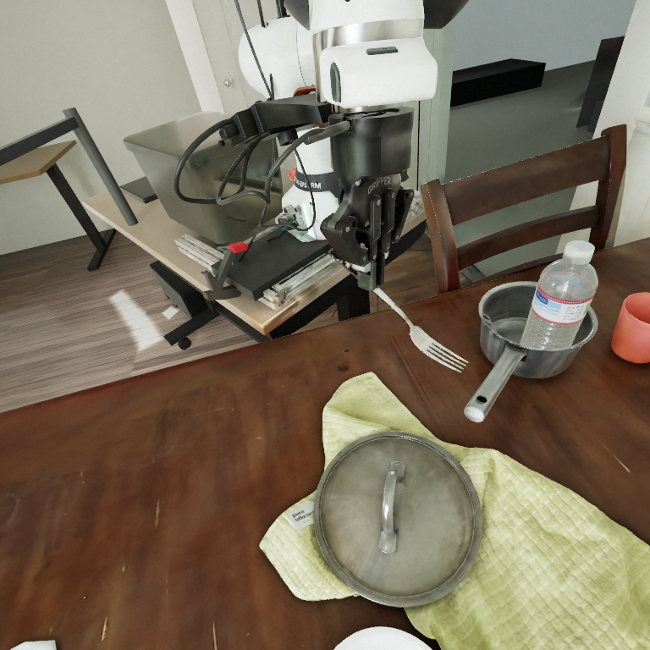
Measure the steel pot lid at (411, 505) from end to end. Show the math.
Real size ≈ 19.0 cm
Opposite edges: (339, 578), (456, 460)
Size in the image = √((456 - 339)² + (578 - 460)²) = 166 px
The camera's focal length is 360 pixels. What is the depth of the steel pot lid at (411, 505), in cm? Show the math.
Distance from the camera = focal length × real size / size in the image = 360 × 19.0 / 166 = 41.2 cm
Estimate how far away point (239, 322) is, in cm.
175.8
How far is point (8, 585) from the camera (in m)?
0.443
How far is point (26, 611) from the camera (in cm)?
41.9
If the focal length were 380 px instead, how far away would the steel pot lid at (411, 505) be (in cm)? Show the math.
Distance from the camera = focal length × real size / size in the image = 380 × 19.0 / 166 = 43.5 cm
